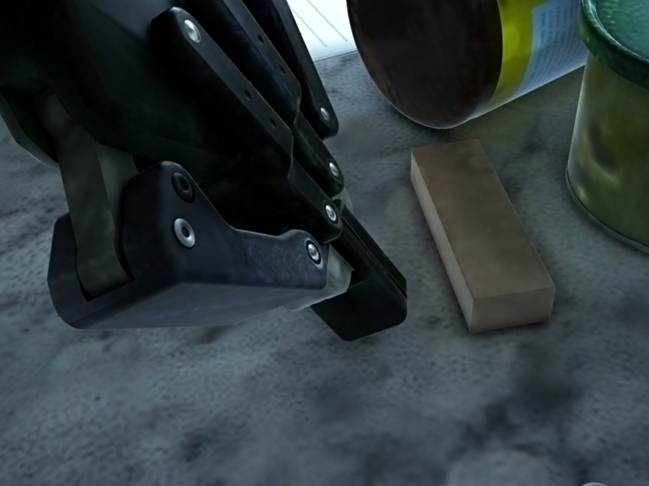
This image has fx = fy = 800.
Please identify which of the wooden block near (505, 273) and pixel (385, 218) is nearest the camera. Weighing the wooden block near (505, 273) against pixel (385, 218) for camera distance, the nearer is the wooden block near (505, 273).
distance camera pixel (441, 88) The depth of pixel (441, 88) is 11.4 in.
Need the farther of pixel (266, 245) and pixel (458, 434) from the camera. In this photo, of pixel (266, 245) and pixel (458, 434), the more distant one is pixel (458, 434).
Say the depth of pixel (278, 354). Pixel (278, 354) has a depth from the camera of 9.4 in.
